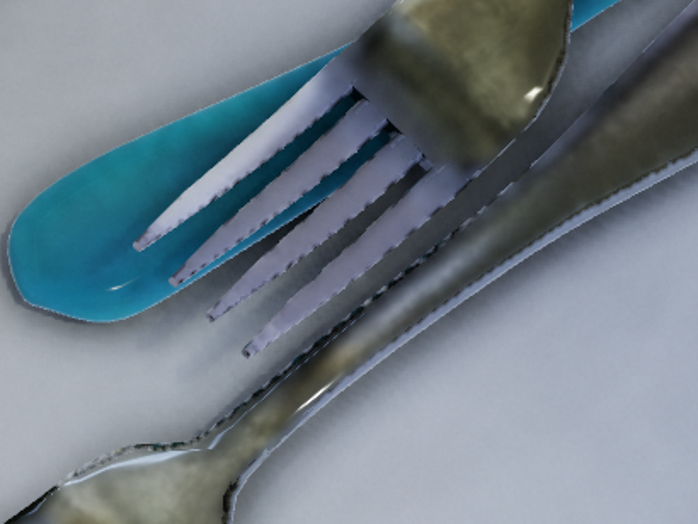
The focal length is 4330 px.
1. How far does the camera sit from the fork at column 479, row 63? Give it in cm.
59.8
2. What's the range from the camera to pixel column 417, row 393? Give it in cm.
59.2
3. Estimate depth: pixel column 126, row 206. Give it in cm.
58.8
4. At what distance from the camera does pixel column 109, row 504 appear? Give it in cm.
57.9
